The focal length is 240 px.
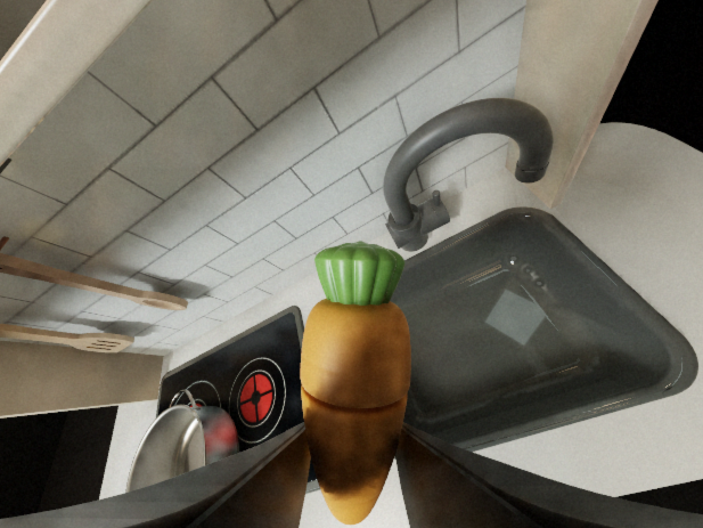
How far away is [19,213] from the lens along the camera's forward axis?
17.0 cm

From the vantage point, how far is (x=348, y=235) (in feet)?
0.96

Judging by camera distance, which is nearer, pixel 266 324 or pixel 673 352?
pixel 673 352

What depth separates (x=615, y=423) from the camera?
0.17 meters

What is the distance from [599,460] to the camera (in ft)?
0.54

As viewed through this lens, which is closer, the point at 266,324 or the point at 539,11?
the point at 539,11

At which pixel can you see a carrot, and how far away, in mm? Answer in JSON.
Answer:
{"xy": [357, 439], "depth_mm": 66}

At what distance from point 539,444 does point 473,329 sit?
11.4cm

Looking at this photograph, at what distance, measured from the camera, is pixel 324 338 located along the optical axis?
0.226 ft

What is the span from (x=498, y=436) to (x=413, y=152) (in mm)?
224

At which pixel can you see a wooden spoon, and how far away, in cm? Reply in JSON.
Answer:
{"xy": [8, 265], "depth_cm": 17.1}

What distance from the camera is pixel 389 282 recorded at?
0.07 meters

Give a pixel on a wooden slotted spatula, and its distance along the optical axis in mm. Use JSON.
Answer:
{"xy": [91, 342], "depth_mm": 282}

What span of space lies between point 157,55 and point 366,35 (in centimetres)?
11.8

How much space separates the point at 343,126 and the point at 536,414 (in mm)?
272

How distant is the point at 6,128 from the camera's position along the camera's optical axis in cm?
5.9

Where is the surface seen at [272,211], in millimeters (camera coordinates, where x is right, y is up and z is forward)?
(-77, 51, 232)

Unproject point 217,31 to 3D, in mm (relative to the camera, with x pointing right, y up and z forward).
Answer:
(-72, 125, 127)

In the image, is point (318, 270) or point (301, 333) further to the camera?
point (301, 333)

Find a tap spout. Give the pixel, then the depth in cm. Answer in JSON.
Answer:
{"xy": [464, 122], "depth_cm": 15.2}

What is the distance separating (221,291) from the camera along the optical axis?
311 mm
